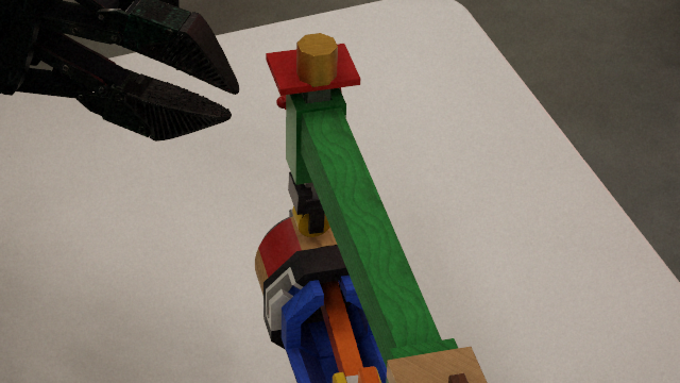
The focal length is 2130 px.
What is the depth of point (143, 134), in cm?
131.5
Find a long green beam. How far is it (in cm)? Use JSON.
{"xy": [329, 148], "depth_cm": 120.8}
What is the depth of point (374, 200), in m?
1.173
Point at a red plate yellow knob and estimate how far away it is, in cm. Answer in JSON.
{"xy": [317, 65], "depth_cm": 121.9}
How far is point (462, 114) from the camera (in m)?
1.645
